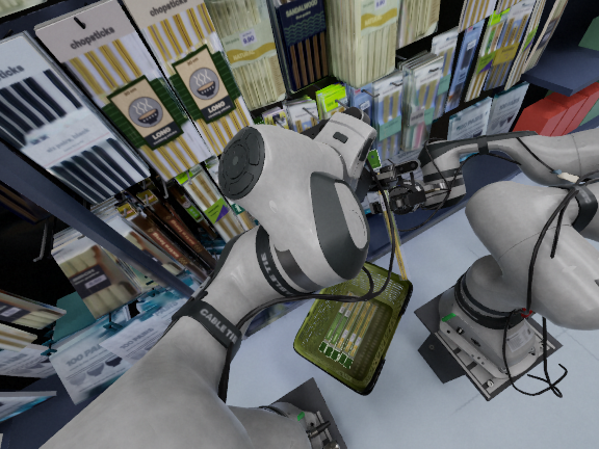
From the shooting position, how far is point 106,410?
10.8 centimetres

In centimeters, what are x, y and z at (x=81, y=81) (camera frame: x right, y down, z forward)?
(-35.6, -23.5, 43.9)

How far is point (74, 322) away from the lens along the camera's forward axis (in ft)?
2.783

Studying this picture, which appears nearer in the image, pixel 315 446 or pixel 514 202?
pixel 514 202

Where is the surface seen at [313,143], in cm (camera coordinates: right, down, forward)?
(1.5, -8.6, 28.2)

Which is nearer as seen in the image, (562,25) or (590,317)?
(590,317)

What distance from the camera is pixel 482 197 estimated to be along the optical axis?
45.4cm

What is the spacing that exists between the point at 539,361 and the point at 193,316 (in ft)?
2.605

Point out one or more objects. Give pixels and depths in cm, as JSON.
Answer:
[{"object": "brown long chopstick packs", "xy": [148, 227], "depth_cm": 67.4}, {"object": "dark blue chopstick pack", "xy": [305, 47], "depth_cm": 63.3}, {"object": "green plastic basket", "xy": [360, 368], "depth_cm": 106.0}]

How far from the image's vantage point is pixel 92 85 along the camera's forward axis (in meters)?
0.448

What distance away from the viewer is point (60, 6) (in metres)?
0.495

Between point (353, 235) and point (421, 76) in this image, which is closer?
point (353, 235)

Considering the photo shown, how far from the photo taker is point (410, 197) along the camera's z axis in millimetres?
576

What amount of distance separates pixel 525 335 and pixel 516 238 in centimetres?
31.8

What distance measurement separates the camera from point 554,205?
15.52 inches

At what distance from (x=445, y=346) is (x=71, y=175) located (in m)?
0.912

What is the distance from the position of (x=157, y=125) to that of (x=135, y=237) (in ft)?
1.040

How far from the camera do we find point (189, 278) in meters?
0.881
